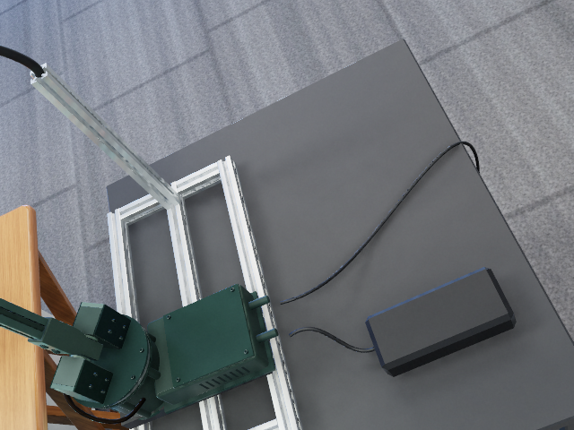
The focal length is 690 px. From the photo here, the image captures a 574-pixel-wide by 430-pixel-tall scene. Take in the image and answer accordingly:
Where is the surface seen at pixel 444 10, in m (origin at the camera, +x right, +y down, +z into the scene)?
(0.412, -0.536, 1.793)

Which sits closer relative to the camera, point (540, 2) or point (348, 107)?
point (348, 107)

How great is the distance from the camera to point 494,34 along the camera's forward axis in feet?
5.561

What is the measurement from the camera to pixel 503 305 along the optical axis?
0.668 meters

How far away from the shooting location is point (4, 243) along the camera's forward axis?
3.164 ft

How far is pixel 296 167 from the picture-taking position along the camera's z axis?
35.00 inches

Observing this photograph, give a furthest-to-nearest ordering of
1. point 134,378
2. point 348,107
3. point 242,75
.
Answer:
point 242,75 > point 348,107 > point 134,378

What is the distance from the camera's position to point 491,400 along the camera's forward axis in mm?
664

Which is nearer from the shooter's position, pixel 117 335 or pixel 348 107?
pixel 117 335

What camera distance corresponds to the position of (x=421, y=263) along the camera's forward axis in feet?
2.491

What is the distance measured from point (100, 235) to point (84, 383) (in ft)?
4.114

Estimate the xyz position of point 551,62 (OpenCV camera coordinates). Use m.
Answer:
(0.615, -0.356, 1.596)

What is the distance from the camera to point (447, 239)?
2.500 feet

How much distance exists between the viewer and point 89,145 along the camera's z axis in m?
2.064

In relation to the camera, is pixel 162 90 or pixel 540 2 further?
pixel 162 90

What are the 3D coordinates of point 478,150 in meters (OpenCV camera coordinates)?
(0.435, -0.148, 1.557)

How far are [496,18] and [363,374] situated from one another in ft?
4.177

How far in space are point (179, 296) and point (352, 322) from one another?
9.14 inches

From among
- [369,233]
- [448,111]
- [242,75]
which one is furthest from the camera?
[242,75]

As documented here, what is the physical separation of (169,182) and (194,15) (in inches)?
53.22

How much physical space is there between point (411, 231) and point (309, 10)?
4.430 feet

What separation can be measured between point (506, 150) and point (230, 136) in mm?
807

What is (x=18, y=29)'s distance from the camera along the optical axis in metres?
2.518
